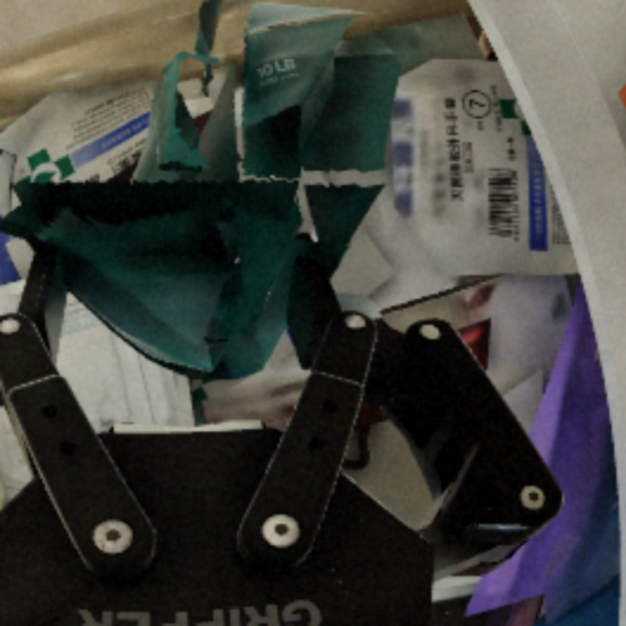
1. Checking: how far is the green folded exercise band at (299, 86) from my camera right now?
124 millimetres
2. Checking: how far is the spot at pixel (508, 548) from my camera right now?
100 millimetres
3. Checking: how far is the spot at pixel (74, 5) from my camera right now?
1042 millimetres
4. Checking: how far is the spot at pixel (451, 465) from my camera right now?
125 millimetres
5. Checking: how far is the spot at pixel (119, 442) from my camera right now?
95 millimetres
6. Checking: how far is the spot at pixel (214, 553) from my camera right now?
82 millimetres
